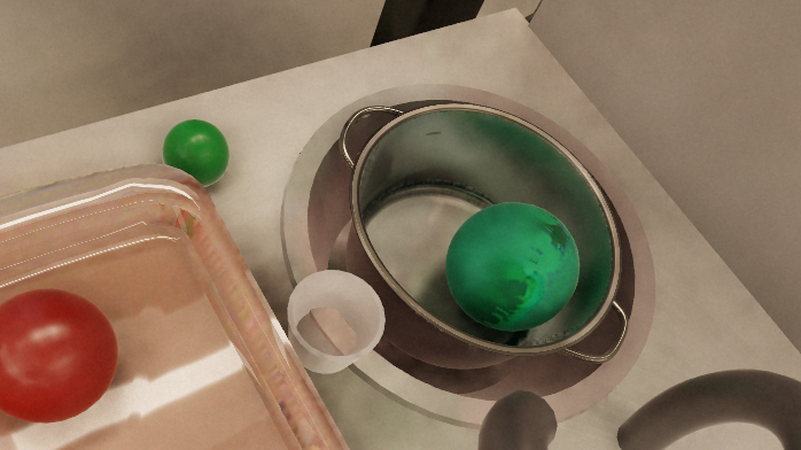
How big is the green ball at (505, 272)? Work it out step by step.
Physical size: about 5.6 cm
Edge pixels: (465, 313), (558, 220)
Size in pixels = sqrt((558 - 465)^2 + (313 - 220)^2) = 132 px
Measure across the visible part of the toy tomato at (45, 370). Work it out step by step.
Physical size: about 3.9 cm
Edge pixels: (45, 288), (45, 423)
Size in pixels = 423 - 288 = 135 px
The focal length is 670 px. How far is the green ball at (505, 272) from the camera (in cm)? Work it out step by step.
Distance from the camera = focal length * physical size / size in pixels = 670 * 5.6 / 132 = 28.4 cm
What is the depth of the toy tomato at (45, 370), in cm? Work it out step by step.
Distance from the camera = focal length * physical size / size in pixels = 670 * 3.9 / 135 = 19.4 cm
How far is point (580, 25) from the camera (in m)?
0.34
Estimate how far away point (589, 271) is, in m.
0.30
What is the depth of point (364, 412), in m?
0.25
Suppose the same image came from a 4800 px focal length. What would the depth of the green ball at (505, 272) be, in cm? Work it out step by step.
Distance from the camera = focal length * physical size / size in pixels = 4800 * 5.6 / 132 = 203.6 cm
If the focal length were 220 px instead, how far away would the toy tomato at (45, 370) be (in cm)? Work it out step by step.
Distance from the camera = focal length * physical size / size in pixels = 220 * 3.9 / 135 = 6.4 cm
